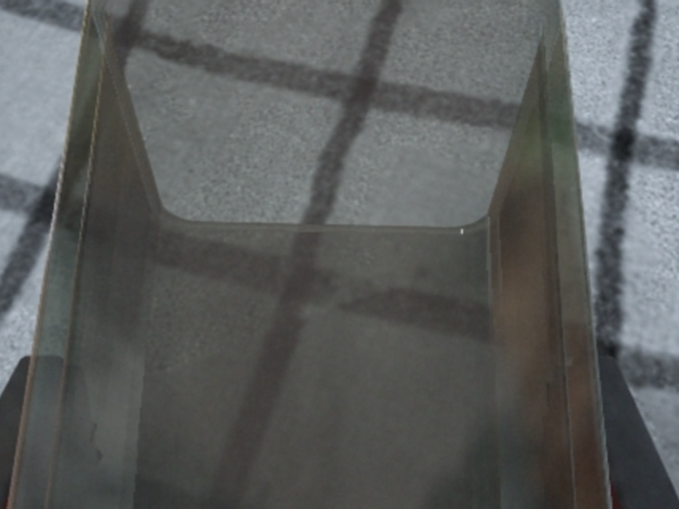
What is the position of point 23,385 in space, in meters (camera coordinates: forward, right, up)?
(0.107, -0.037, -0.015)

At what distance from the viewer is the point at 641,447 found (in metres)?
0.098

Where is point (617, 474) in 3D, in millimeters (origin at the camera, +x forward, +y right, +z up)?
(94, 29, -23)

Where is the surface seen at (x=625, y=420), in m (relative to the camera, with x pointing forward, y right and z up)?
(0.101, 0.032, -0.018)

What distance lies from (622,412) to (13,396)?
6.9cm

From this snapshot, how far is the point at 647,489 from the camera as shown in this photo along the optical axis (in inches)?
3.65

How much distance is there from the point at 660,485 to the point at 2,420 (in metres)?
0.071

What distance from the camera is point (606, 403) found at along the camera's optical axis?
104mm

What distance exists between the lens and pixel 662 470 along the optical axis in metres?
0.095

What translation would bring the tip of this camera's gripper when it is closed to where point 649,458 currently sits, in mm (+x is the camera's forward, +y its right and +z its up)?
(-20, 35, -1)

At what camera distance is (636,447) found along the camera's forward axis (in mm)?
98

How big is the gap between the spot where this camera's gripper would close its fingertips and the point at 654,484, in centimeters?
4.2

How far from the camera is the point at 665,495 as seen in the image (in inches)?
3.62

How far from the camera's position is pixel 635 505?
0.091 meters

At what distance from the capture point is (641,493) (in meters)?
0.092

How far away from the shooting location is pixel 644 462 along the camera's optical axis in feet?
0.315
